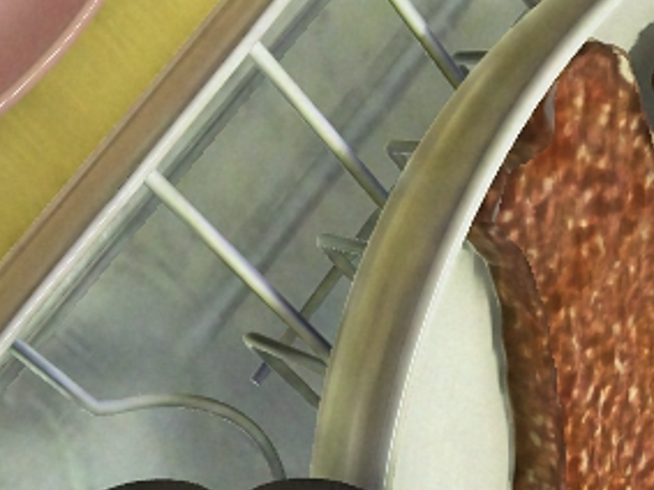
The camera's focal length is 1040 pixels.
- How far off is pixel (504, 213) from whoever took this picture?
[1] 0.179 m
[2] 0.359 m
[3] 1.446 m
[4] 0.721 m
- 1
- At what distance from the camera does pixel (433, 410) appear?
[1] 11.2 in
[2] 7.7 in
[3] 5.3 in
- 2
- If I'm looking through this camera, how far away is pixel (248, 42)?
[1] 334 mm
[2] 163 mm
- 2
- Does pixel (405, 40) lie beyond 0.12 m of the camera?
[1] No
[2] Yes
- 2
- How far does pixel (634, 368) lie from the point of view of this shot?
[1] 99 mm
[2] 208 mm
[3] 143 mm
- 2
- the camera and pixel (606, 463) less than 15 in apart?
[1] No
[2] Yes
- 2
